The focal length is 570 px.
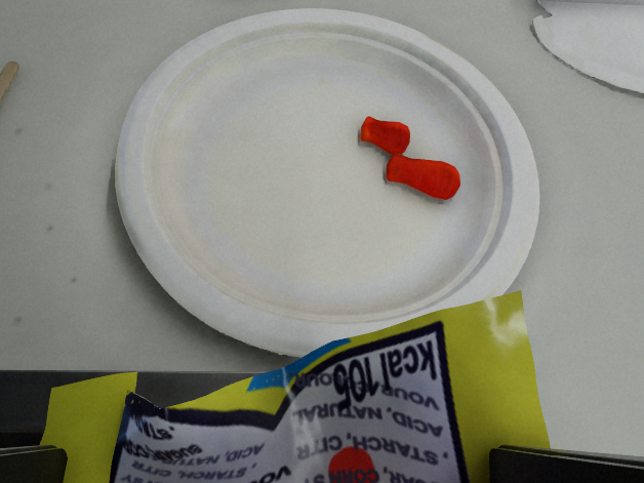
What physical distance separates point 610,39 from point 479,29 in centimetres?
6.1

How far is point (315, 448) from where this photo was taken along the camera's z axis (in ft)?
0.287

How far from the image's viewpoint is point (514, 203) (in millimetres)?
199

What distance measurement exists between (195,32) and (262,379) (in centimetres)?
20.3

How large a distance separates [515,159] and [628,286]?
60 mm

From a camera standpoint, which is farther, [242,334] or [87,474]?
[242,334]

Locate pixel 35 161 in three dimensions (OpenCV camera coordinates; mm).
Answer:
(-108, -30, 208)

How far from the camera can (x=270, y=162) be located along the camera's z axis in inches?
8.48

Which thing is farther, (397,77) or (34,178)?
(397,77)

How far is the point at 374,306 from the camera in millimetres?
187

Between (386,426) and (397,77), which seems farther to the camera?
(397,77)

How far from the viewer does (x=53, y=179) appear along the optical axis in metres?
0.205

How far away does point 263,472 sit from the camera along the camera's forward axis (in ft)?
0.276

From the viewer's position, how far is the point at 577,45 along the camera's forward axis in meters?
0.263

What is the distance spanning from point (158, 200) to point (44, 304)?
5.0 cm

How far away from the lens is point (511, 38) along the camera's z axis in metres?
0.264

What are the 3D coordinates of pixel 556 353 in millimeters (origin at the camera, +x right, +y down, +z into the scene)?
(77, 37, 190)

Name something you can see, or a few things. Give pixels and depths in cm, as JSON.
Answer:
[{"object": "jelly sweet", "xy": [424, 177], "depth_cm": 21.0}]
